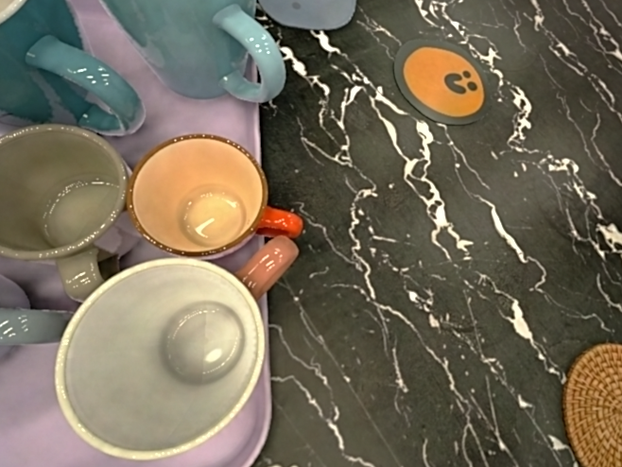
<question>How far does the yellow orange smiley coaster at (442, 95) lie from the point of view of this shot, in cm? Roughly is fine.</question>
<answer>Around 29 cm</answer>
<question>Tell me the distance between the yellow orange smiley coaster at (442, 95) and the small red cup at (192, 206). (in cm) Roughly is fine.</question>
<answer>Around 21 cm</answer>
<question>Say the depth of the pink cup at (166, 391). (in cm) Roughly is fine.</question>
<answer>Around 20 cm</answer>
<question>Which one's further back, the small red cup at (192, 206) or the surface at (589, 27)?</question>
<answer>The surface at (589, 27)</answer>
<question>At what distance from the camera does the surface at (434, 433) appear, in cm? Roughly is fine.</question>
<answer>Around 23 cm</answer>
<question>what is distance of the surface at (547, 454) to the camera
(in cm) Roughly is fine.</question>
<answer>Around 24 cm</answer>
